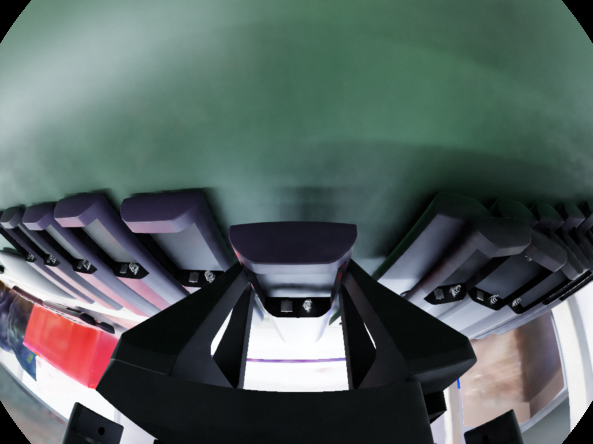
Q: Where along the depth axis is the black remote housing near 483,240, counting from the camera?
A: 2.9 in
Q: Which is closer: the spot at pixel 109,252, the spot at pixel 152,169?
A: The spot at pixel 152,169
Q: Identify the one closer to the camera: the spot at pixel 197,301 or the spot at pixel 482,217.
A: The spot at pixel 197,301
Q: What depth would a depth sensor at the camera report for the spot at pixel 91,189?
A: 3.4 in
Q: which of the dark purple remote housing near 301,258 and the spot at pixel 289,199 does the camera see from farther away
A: The spot at pixel 289,199
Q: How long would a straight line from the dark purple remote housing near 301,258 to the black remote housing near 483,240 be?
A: 2.9 in
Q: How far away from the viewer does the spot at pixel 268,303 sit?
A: 4.9 in
